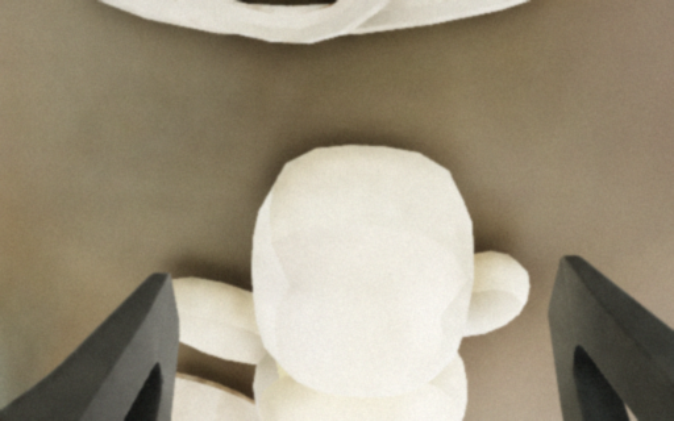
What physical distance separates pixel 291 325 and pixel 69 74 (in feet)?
0.199

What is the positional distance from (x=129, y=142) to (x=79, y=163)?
1.3 centimetres

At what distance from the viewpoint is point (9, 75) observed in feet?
0.463

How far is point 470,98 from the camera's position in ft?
0.450

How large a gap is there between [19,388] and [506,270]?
0.466 ft

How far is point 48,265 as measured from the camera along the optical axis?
17.8 centimetres

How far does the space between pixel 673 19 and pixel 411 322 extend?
0.064 meters

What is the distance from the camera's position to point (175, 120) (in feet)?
0.477

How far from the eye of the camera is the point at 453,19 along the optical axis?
0.399 ft

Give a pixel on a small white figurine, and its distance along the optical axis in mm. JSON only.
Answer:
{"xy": [338, 291], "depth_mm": 123}

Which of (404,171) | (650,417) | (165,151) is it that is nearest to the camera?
(650,417)

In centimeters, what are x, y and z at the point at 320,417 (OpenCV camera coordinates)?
(-0.3, 4.4, 16.3)

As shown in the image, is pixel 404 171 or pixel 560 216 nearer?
pixel 404 171

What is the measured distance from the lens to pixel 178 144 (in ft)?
0.491

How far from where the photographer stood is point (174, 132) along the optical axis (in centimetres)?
14.8

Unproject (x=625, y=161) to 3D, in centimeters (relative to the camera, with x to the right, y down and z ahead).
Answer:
(5.4, -0.9, 14.4)

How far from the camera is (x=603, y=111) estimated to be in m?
0.137

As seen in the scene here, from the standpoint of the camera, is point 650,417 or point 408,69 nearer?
point 650,417
